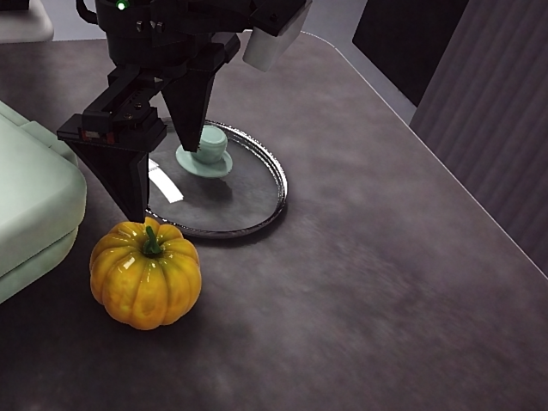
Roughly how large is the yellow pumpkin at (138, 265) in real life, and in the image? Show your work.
True size ~ 8.0 cm
Endpoints: (108, 232), (183, 315)
Size in pixels = sqrt((183 - 108)**2 + (315 - 232)**2) = 112 px
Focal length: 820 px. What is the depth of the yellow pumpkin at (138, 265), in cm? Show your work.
Depth = focal length * true size / size in pixels = 820 * 8.0 / 112 = 58.6 cm
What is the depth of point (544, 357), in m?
0.650
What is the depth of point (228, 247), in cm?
67.6
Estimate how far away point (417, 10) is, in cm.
226.0
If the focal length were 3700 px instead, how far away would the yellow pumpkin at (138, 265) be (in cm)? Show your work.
Depth = focal length * true size / size in pixels = 3700 * 8.0 / 112 = 264.3 cm
